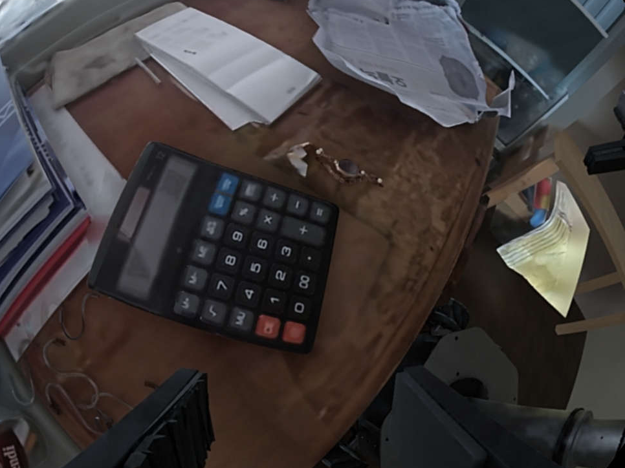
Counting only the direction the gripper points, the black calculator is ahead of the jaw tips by 0.111 m.
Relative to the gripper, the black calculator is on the left.
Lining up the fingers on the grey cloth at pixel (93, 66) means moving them 0.254 m to the left and 0.274 m up.
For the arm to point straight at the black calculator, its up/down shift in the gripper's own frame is 0.056 m up.
